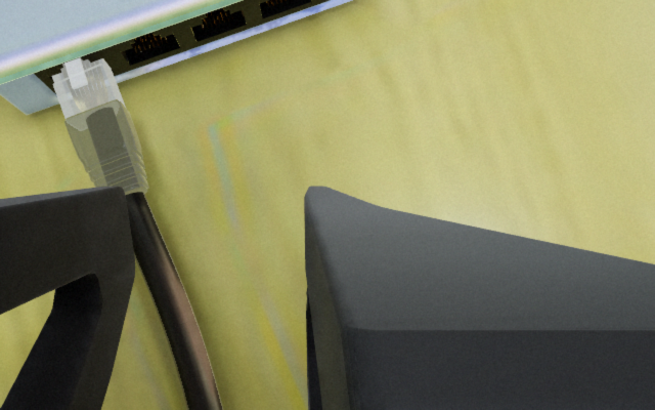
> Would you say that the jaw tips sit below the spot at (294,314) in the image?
no
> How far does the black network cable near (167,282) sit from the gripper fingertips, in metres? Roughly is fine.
approx. 0.04m
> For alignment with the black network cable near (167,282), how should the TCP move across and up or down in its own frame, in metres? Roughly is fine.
0.02m to the left, 0.03m down
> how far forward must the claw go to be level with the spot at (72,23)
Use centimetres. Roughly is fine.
approx. 5cm
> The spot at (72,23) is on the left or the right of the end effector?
left
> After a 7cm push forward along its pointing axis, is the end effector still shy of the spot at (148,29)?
no
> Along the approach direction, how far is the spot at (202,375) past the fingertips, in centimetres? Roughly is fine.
approx. 2cm
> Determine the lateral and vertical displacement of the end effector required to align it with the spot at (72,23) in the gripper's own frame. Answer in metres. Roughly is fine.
0.04m to the left, 0.02m up
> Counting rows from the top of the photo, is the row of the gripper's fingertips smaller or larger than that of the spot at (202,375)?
smaller
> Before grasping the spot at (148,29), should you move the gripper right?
no
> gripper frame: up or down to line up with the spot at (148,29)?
up
